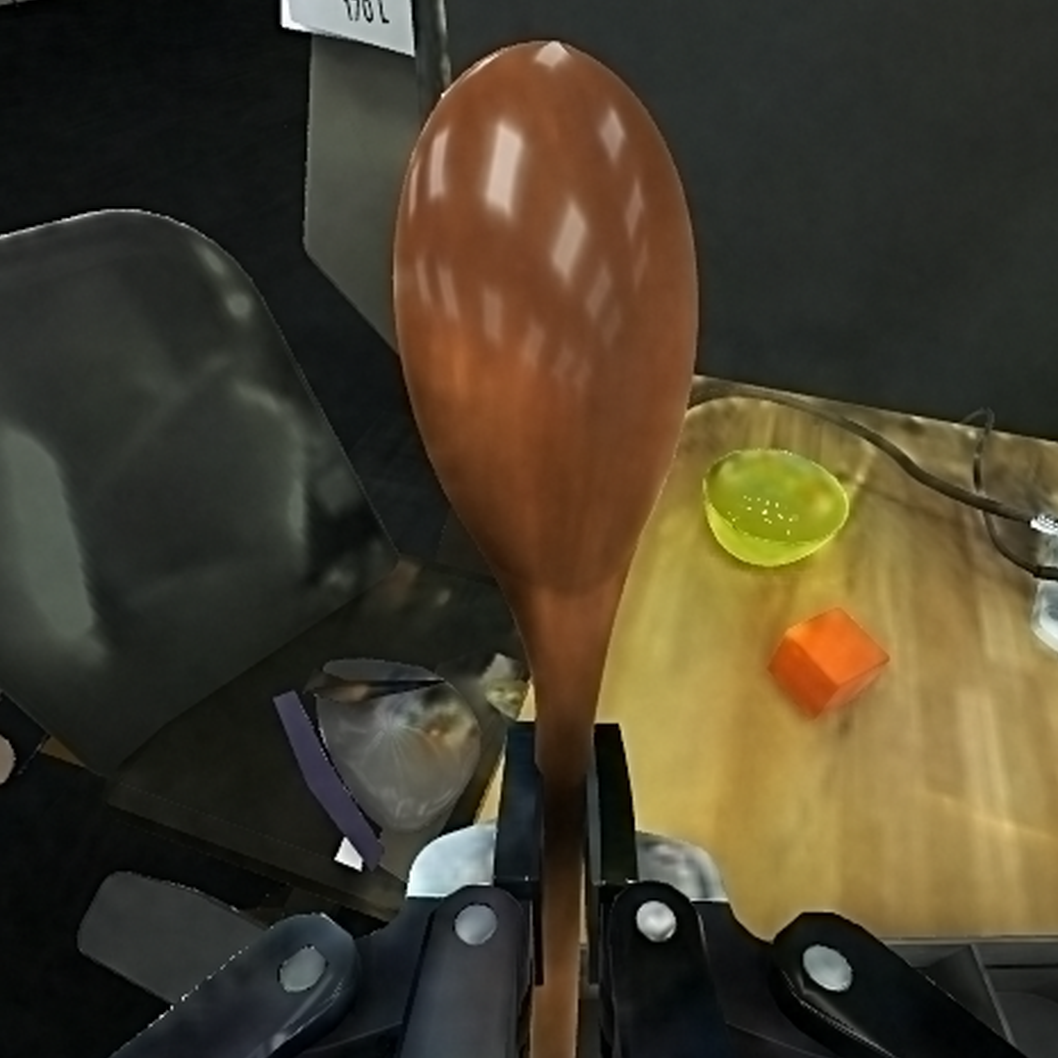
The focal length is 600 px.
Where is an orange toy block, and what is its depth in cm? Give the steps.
Position in the image: (817, 649)
Endpoints: (790, 695), (859, 627)
Size in the image = sqrt((859 - 790)**2 + (695 - 627)**2) = 97 px
Real size ~ 6.8 cm
Depth = focal length * real size / size in the image = 600 * 6.8 / 97 = 42.1 cm
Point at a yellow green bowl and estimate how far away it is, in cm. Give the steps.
Position in the image: (781, 510)
Endpoints: (705, 507), (848, 507)
Size in the image = 848 - 705 = 143 px
Real size ~ 12.3 cm
Depth = focal length * real size / size in the image = 600 * 12.3 / 143 = 51.6 cm
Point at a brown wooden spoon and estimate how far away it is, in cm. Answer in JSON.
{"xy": [533, 469], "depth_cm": 7.0}
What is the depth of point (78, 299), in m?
0.541
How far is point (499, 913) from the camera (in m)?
0.073
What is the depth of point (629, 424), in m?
0.071
